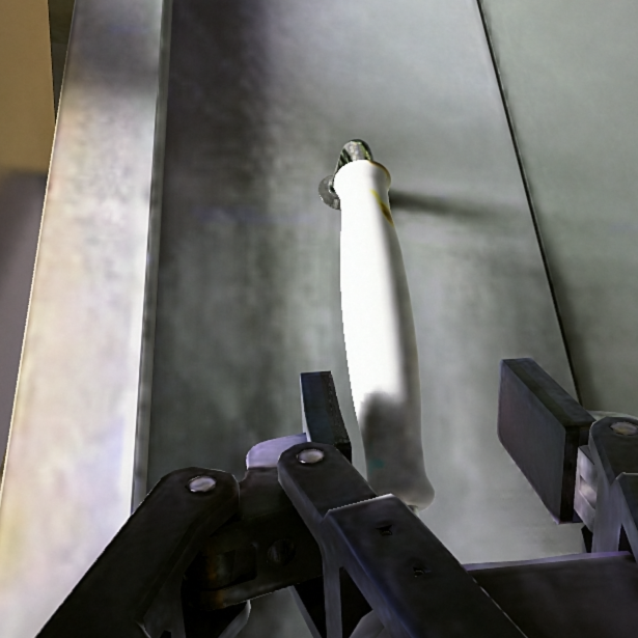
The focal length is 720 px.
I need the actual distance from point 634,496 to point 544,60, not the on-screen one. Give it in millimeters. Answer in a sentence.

The Euclidean distance from point 634,496 to point 544,60 measures 245 mm.

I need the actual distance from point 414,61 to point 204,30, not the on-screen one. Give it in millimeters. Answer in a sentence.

The Euclidean distance from point 414,61 to point 204,30 measures 82 mm.

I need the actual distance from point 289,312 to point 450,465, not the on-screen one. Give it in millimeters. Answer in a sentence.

The Euclidean distance from point 289,312 to point 450,465 measures 64 mm.

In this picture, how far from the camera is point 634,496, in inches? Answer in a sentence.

Looking through the camera, point 634,496 is about 4.0 in away.

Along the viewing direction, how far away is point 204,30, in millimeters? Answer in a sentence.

The camera is separated from point 204,30 by 269 mm.

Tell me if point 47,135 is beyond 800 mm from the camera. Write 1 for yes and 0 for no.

0

